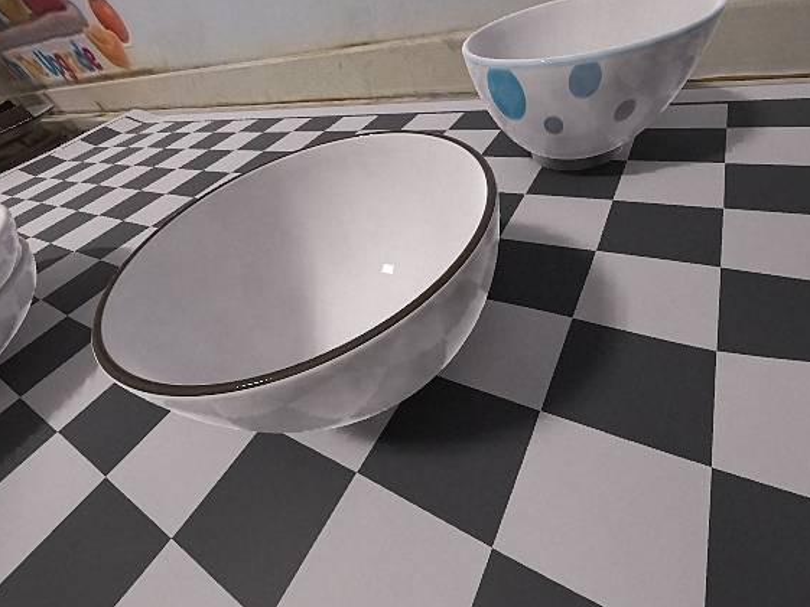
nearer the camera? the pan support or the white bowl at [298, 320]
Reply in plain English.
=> It looks like the white bowl is nearer.
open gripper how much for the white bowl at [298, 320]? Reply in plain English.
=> 91 mm
